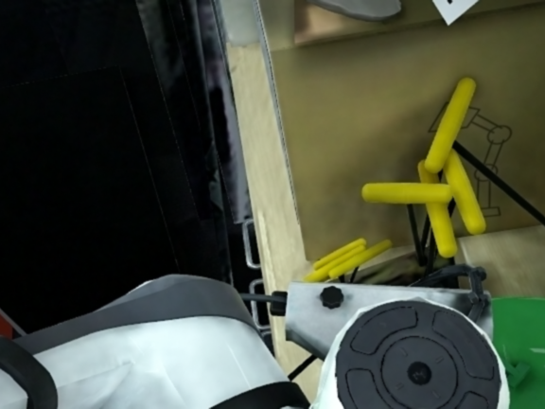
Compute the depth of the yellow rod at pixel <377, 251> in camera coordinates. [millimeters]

Approximately 875 millimeters

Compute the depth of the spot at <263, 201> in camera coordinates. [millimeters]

Approximately 1143 millimeters

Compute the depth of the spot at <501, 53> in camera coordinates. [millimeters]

Approximately 848 millimeters

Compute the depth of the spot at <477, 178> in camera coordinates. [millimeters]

Approximately 970 millimeters

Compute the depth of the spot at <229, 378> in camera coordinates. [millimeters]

Approximately 377 millimeters

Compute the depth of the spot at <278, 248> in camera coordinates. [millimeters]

Approximately 1073 millimeters

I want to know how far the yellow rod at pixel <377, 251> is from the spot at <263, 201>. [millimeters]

Approximately 301 millimeters

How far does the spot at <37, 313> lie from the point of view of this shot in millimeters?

Approximately 2146 millimeters

